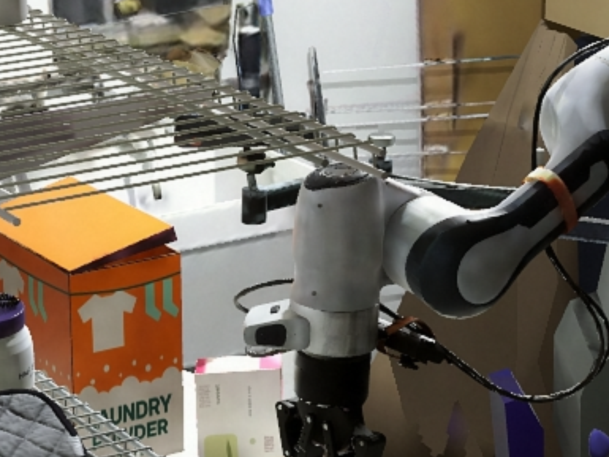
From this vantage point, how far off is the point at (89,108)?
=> Depth: 1.70m.
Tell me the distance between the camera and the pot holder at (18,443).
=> About 1.97m.
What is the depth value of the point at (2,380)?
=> That's 2.09m.
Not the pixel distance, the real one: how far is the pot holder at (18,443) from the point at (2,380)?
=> That's roughly 0.14m.
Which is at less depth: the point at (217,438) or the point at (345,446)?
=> It looks like the point at (345,446) is nearer.
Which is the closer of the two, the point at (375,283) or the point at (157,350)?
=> The closer one is the point at (375,283).
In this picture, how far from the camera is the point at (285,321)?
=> It's about 2.08m away.
